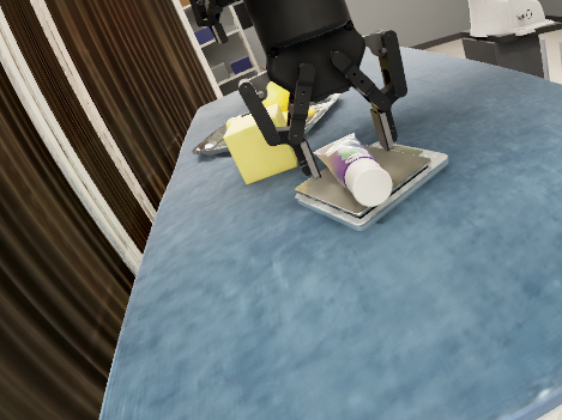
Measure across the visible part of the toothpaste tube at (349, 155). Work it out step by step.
Physical size ≈ 3.8 cm
Edges: (331, 172), (362, 144)
Size in the image = √((362 − 331)² + (172 − 144)²) = 42 px
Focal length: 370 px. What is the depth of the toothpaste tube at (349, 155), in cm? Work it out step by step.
Depth = focal length × physical size / size in the image = 370 × 3.8 / 42 = 33.5 cm
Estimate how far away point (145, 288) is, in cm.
35.2
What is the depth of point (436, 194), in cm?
30.6
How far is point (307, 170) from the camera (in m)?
0.324
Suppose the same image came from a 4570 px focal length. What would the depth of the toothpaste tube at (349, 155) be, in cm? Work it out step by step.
Depth = focal length × physical size / size in the image = 4570 × 3.8 / 42 = 413.5 cm
